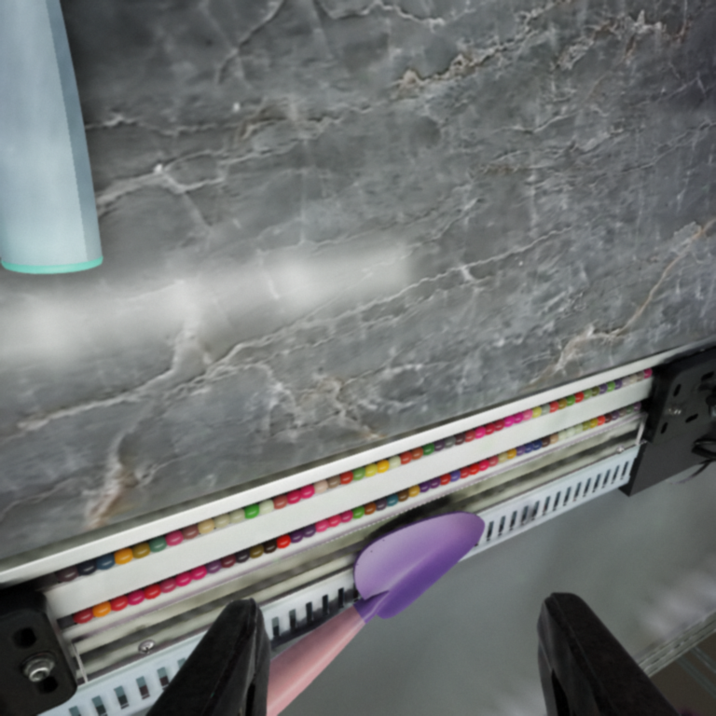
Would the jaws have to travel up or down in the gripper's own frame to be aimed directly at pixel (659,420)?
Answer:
Down.
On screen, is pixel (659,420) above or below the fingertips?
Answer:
Above.
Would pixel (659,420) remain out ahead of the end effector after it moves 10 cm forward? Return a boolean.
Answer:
True
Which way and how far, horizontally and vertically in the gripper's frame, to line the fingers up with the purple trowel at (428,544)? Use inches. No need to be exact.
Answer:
Right: 1 in and down: 7 in.
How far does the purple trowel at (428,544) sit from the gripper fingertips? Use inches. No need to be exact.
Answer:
10 in.
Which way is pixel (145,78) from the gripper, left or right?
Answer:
Left.
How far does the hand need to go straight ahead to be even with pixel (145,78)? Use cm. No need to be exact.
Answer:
13 cm.
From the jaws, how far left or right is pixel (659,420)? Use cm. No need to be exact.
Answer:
Right: 22 cm.
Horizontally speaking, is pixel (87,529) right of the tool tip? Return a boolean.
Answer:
False
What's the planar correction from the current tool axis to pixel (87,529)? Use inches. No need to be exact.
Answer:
Left: 5 in and down: 3 in.
